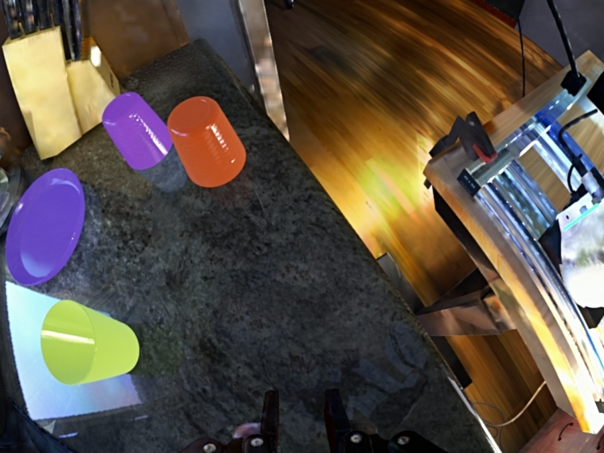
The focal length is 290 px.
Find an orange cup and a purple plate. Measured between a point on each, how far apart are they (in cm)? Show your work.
Orange cup: at (207, 130), depth ≈ 27.1 cm
Purple plate: at (45, 250), depth ≈ 31.9 cm
Offset in the image plane ≈ 30.2 cm
Depth offset = 31.9 − 27.1 = 4.8 cm
Straight-line distance = √(offset in the image plane² + depth offset²) = √(30.2² + 4.8²) = 30.6 cm
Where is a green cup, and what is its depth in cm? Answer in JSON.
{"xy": [83, 345], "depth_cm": 22.9}
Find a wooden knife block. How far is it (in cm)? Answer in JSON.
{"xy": [40, 62], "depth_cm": 28.0}
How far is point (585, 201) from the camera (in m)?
0.302
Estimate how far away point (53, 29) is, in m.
0.262
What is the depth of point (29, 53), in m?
0.259
